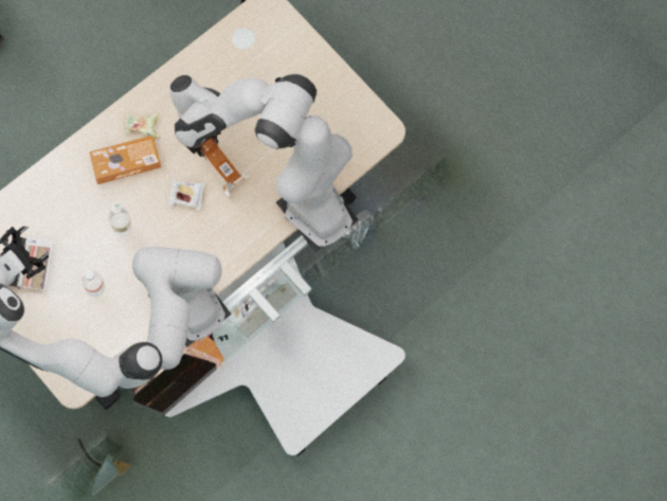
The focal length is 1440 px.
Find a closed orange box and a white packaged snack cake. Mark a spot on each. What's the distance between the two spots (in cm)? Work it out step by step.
Closed orange box: at (122, 163), depth ≈ 452.4 cm
White packaged snack cake: at (183, 193), depth ≈ 452.2 cm
Offset in the image plane ≈ 21.5 cm
Depth offset = 452.4 − 452.2 = 0.2 cm
Distance = √(offset in the image plane² + depth offset²) = √(21.5² + 0.2²) = 21.5 cm
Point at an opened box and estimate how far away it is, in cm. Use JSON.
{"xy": [209, 151], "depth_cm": 449.0}
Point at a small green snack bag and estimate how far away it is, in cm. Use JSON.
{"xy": [139, 124], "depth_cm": 458.4}
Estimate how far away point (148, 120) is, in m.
4.598
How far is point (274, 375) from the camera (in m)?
4.932
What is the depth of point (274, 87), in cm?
393.2
